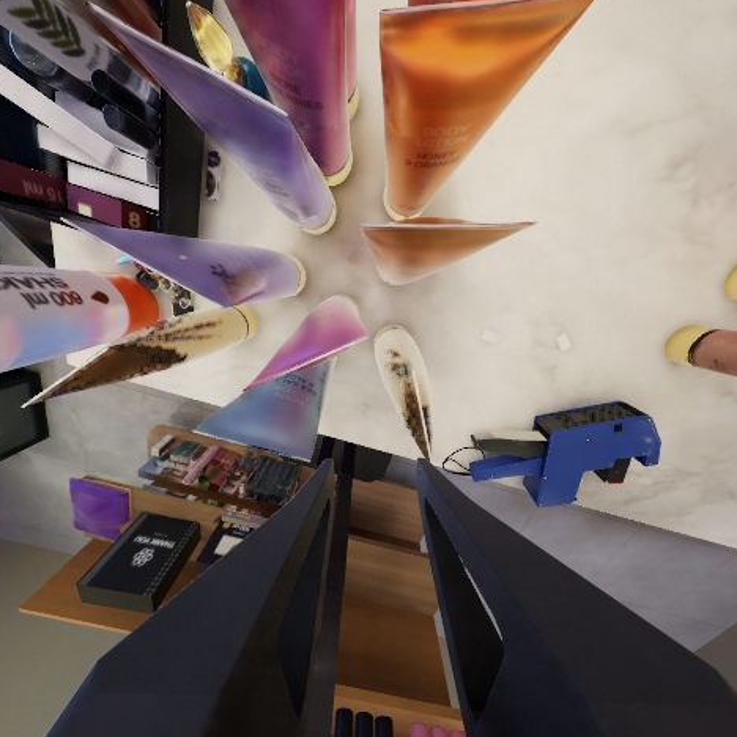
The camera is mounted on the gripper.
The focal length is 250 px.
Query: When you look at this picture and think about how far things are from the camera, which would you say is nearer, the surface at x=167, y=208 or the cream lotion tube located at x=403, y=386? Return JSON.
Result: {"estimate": "cream lotion tube located at x=403, y=386"}
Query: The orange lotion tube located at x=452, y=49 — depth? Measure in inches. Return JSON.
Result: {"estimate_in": 3.8}
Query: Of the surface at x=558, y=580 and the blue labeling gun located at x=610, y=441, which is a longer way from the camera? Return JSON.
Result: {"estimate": "blue labeling gun located at x=610, y=441"}
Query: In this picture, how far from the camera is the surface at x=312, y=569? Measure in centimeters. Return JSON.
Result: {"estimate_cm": 7.7}
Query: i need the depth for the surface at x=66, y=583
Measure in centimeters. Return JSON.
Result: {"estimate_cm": 95.1}
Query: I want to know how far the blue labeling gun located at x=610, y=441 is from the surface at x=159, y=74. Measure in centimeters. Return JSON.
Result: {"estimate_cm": 49.2}
